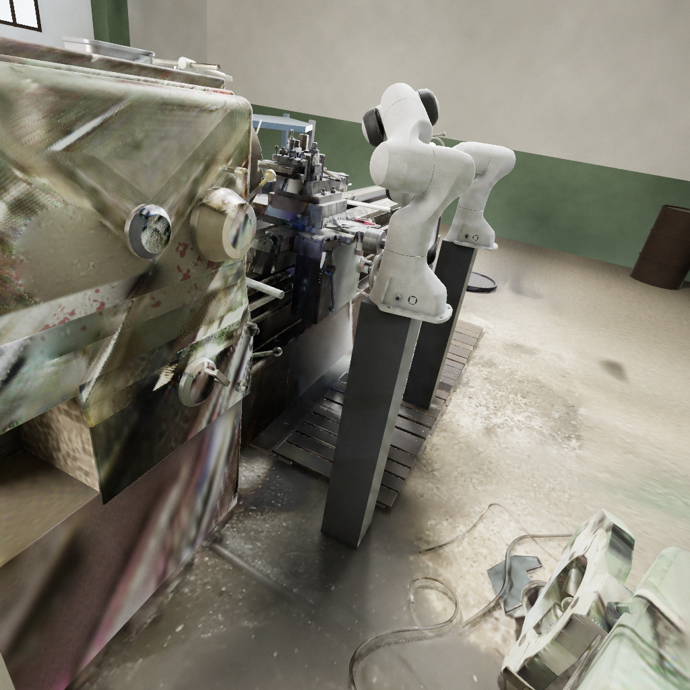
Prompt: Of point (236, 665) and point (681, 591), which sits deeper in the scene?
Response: point (236, 665)

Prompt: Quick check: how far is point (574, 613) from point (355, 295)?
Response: about 1.57 m

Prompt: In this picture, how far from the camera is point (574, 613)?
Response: about 0.99 m

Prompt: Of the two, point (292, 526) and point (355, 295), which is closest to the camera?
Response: point (292, 526)

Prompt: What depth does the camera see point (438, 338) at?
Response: about 2.09 m

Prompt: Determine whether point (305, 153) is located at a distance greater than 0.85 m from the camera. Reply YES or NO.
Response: YES

